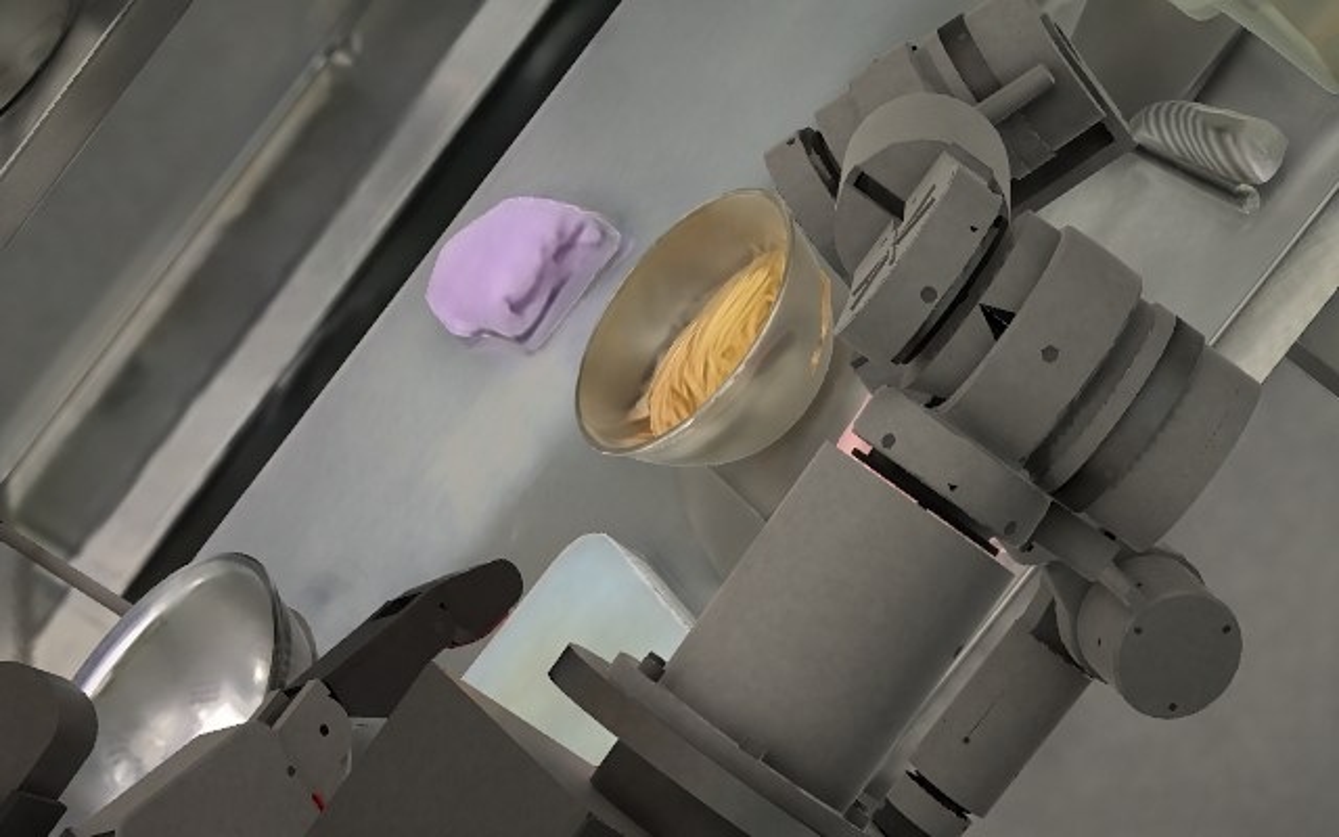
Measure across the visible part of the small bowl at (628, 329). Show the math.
Physical size ≈ 16.0 cm
Opposite edges: (603, 453), (809, 248)
Size in pixels = √((809 - 603)² + (453 - 248)²) = 291 px
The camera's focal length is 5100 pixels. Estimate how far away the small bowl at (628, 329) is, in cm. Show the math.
Distance = focal length · physical size / size in pixels = 5100 · 16.0 / 291 = 280.4 cm
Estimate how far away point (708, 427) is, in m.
2.771
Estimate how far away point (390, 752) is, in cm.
205.9
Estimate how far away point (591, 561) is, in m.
2.847
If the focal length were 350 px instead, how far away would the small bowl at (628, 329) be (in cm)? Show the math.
Distance = focal length · physical size / size in pixels = 350 · 16.0 / 291 = 19.2 cm
